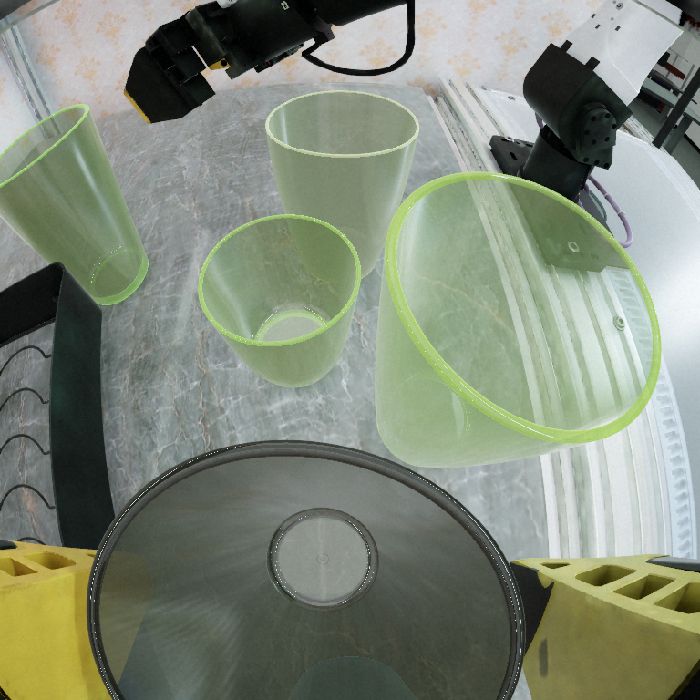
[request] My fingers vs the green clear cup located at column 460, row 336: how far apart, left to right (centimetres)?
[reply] Just about 6.4 centimetres right.
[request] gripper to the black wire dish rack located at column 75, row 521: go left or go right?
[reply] From what I can see, left.
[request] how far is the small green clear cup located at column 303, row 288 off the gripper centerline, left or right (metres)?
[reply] 0.023 metres left, roughly.
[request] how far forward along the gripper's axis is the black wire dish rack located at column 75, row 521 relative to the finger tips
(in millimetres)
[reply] The black wire dish rack located at column 75, row 521: 38 millimetres.
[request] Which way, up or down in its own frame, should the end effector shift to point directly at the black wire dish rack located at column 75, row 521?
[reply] For pointing at the black wire dish rack located at column 75, row 521, the required vertical shift in the gripper frame is down.
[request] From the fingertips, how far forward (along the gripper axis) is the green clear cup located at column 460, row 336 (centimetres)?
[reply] I'd say 10.6 centimetres.
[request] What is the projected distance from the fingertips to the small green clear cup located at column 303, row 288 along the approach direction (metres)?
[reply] The small green clear cup located at column 303, row 288: 0.145 metres.
